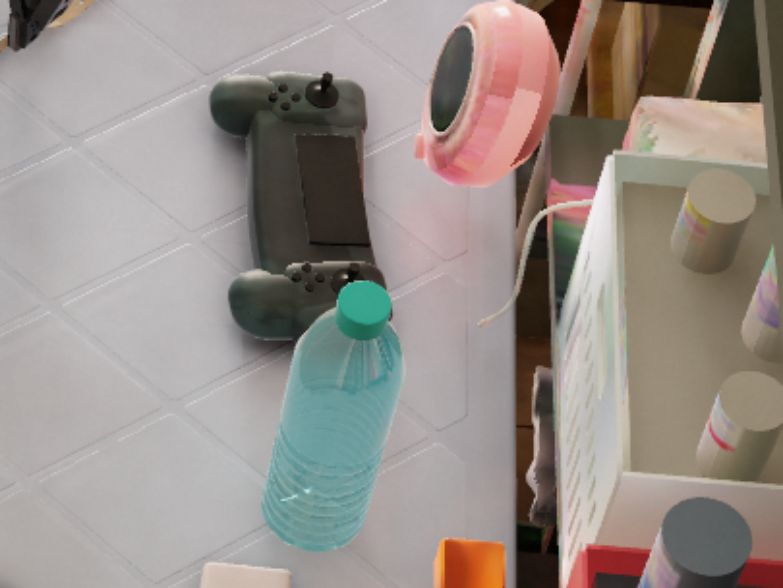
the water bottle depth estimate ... 1.93 metres
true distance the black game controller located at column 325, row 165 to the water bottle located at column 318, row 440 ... 0.31 metres
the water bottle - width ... 0.07 metres
